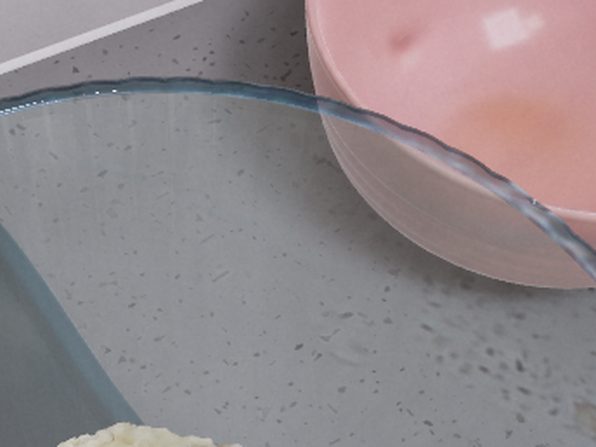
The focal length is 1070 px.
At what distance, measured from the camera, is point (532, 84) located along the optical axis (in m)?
0.375

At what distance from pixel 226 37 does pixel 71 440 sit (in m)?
0.267

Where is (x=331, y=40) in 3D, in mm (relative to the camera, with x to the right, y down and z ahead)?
(10, -56, 337)

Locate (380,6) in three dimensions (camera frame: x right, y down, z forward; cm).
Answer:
(2.6, -7.1, 35.9)

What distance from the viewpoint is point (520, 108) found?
0.370m

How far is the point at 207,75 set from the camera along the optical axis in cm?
37.5

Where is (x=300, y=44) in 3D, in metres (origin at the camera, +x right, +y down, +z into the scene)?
(0.001, -0.063, 0.387)

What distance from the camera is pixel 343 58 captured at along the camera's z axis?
347 mm

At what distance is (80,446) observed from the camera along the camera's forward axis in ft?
0.446

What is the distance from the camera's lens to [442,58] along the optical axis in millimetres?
372

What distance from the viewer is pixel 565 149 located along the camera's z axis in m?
0.360

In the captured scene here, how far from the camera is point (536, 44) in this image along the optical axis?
37.7 cm

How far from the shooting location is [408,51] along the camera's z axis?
1.204 feet
